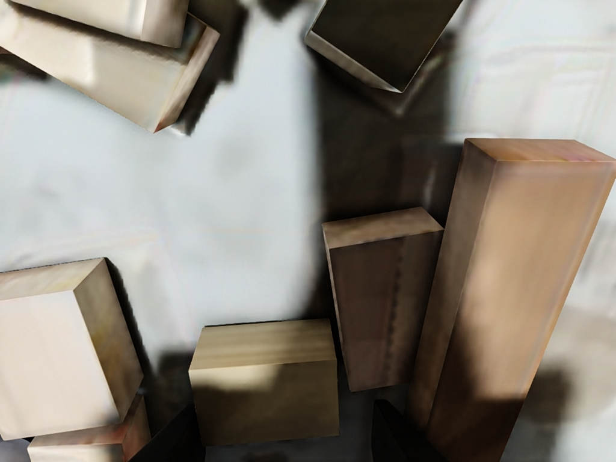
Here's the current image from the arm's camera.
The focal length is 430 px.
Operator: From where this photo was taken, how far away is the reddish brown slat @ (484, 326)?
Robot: 7.1 cm
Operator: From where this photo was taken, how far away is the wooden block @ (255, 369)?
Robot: 8.7 cm
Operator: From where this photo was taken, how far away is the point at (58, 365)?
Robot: 8.5 cm
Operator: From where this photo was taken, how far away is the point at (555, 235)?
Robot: 6.4 cm
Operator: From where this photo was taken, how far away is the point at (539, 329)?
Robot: 7.3 cm
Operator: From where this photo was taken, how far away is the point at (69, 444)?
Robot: 9.2 cm
